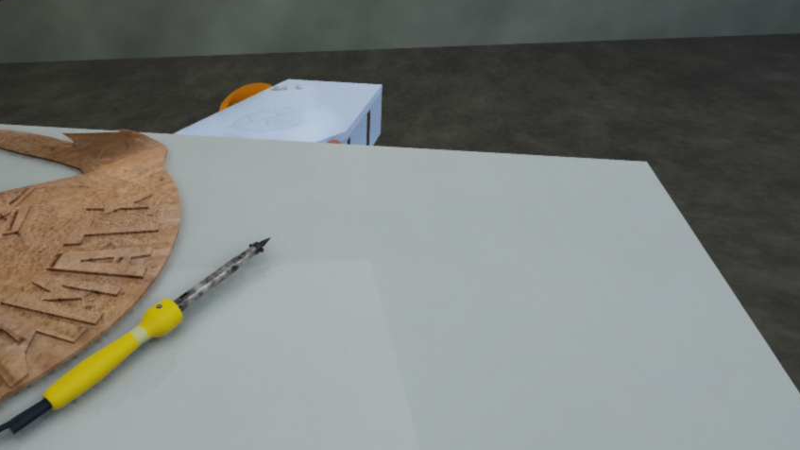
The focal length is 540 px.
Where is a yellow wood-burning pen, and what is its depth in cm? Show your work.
Location: (158, 326)
Edge pixels: (8, 427), (264, 245)
Span in pixels = sqrt((264 - 8)**2 + (427 - 245)**2) = 314 px
True span ~ 23.2 cm
Depth = focal length * true span / span in pixels = 540 * 23.2 / 314 = 39.9 cm
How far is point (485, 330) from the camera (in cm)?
41.2
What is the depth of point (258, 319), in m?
0.427
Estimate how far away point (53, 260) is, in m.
0.487
